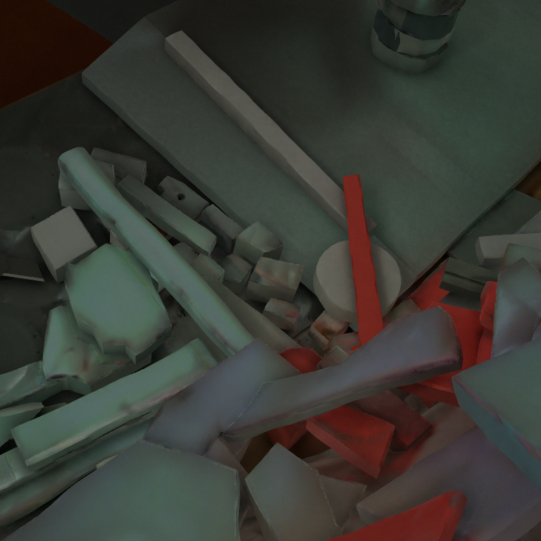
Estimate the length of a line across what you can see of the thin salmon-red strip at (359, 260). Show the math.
Physical size ~ 1.8 cm
Endpoints: (351, 261), (372, 259)
Apparent size = sqrt((372 - 351)**2 + (261 - 259)**2) = 21 px
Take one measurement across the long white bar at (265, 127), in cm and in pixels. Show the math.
Physical size ~ 2.6 cm
Endpoints: (253, 140), (273, 120)
Apparent size = sqrt((273 - 253)**2 + (140 - 120)**2) = 28 px
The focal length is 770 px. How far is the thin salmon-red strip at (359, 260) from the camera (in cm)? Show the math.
Depth = focal length * physical size / apparent size = 770 * 1.8 / 21 = 66.0 cm
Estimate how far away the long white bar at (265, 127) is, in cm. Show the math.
Depth = focal length * physical size / apparent size = 770 * 2.6 / 28 = 71.5 cm
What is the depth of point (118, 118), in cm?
75.0
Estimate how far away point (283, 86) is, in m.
0.779
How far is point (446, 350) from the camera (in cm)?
45.3
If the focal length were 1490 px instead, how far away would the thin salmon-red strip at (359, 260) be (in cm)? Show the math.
Depth = focal length * physical size / apparent size = 1490 * 1.8 / 21 = 127.7 cm
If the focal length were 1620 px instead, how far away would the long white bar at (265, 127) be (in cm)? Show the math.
Depth = focal length * physical size / apparent size = 1620 * 2.6 / 28 = 150.4 cm
